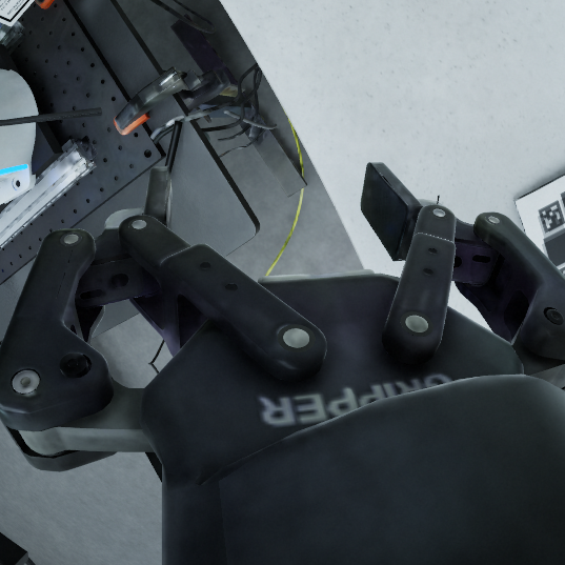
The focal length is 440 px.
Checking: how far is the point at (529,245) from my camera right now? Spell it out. twelve centimetres
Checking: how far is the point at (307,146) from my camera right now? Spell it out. thirty-seven centimetres
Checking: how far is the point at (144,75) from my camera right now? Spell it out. forty-two centimetres
